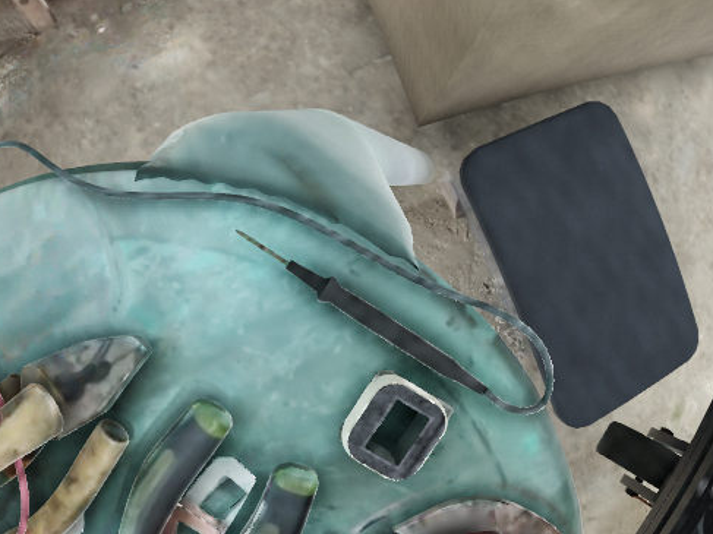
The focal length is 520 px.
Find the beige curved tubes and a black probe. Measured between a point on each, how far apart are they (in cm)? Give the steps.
Beige curved tubes: pixel (24, 422), depth ≈ 16.9 cm
Black probe: pixel (353, 306), depth ≈ 18.3 cm
Gap across the image ≈ 12.9 cm
Depth gap = 18.3 - 16.9 = 1.4 cm
Total distance = sqrt(gap across the image^2 + depth gap^2) = sqrt(12.9^2 + 1.4^2) = 13.0 cm
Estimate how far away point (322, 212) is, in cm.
19.7
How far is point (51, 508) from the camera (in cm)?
18.5
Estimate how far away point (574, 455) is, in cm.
62.5
